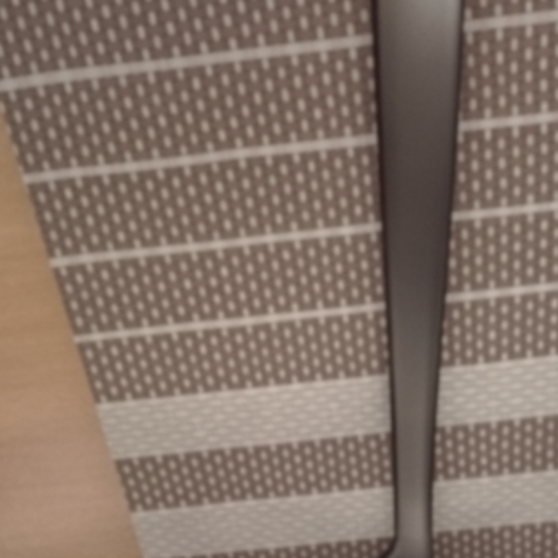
Between the spot at pixel <527, 167> and the spot at pixel <123, 456>, the one closer to the camera is the spot at pixel <527, 167>.
Between the spot at pixel <323, 276> and the spot at pixel <47, 465>, the one closer to the camera is the spot at pixel <323, 276>.
The actual distance between the spot at pixel <47, 465> and the spot at pixel <371, 354> is close to 0.062 metres.
The camera is separated from the spot at pixel <356, 19> by 0.096 metres.
Measured from the camera, the spot at pixel <35, 189> is 0.109 metres away.
In the real scene, the spot at pixel <35, 189> and the spot at pixel <323, 276> are separated by 0.043 metres, point to point.
Relative to the camera, the spot at pixel <371, 354> sits at a depth of 0.113 metres.
